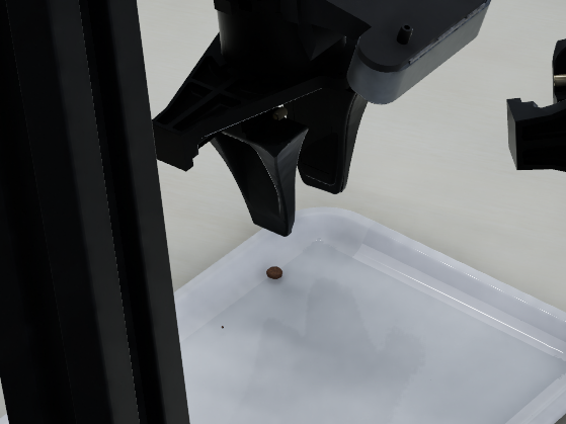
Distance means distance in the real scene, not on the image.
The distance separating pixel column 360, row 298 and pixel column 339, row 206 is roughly 79 mm.
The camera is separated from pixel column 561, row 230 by 1132 mm.
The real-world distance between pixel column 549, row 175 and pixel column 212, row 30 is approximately 235 mm.
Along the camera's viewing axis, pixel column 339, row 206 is 1159 mm out.
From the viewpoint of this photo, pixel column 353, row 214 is 1132 mm away.
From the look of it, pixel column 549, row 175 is 1168 mm from the camera.
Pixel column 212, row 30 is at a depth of 1300 mm.
